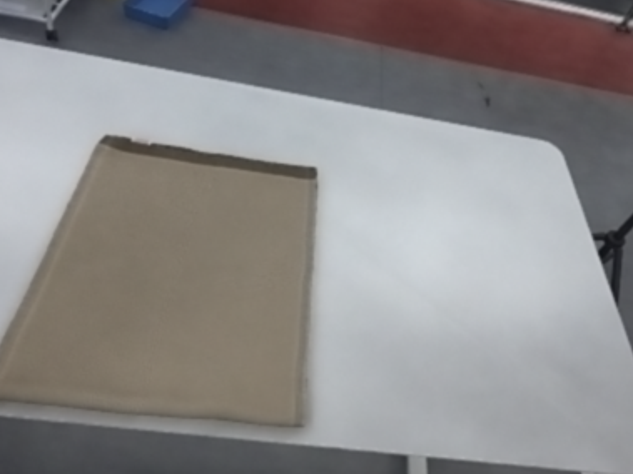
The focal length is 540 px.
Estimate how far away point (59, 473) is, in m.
1.189
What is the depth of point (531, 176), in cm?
98.1
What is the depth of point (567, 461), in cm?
64.5
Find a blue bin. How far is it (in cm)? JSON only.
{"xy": [166, 20], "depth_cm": 232.4}
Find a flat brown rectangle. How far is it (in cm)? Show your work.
Location: (122, 324)
Edges: (38, 266), (310, 293)
Apparent span = sqrt((310 - 38)^2 + (293 - 266)^2) = 273 px
True span ≈ 33.2 cm
Depth = focal length * true span / apparent span = 540 * 33.2 / 273 = 65.7 cm
